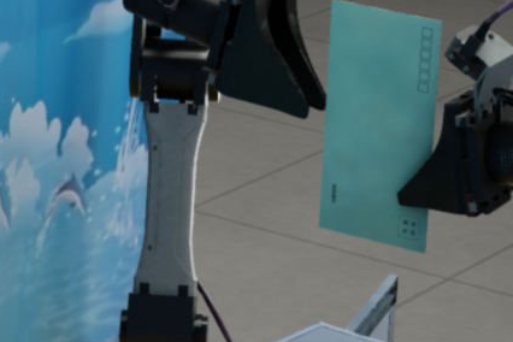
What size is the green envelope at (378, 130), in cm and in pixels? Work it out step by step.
Real size ≈ 21.6 cm
Edge pixels: (370, 239), (387, 9)
Size in pixels = sqrt((387 - 370)^2 + (239 - 9)^2) = 231 px
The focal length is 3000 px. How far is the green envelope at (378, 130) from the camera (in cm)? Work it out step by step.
Depth = focal length * real size / size in pixels = 3000 * 21.6 / 231 = 280.5 cm
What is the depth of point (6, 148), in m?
3.105
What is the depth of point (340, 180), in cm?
271.5
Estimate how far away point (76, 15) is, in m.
3.183
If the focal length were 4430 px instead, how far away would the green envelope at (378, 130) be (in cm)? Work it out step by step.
Depth = focal length * real size / size in pixels = 4430 * 21.6 / 231 = 414.2 cm
